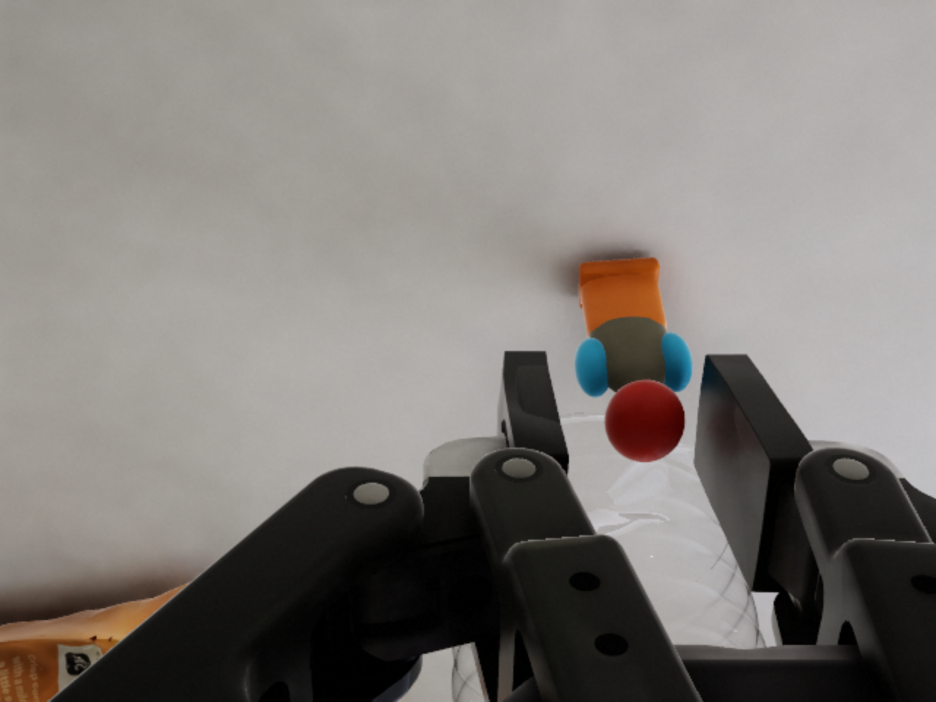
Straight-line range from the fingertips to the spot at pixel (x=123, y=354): 10 cm.
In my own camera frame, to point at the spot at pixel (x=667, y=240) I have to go up.
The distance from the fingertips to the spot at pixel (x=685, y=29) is 6 cm.
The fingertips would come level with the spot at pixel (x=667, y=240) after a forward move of 3 cm.
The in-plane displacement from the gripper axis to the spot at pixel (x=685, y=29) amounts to 1 cm to the right and 6 cm up.
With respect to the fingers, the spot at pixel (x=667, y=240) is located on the right.
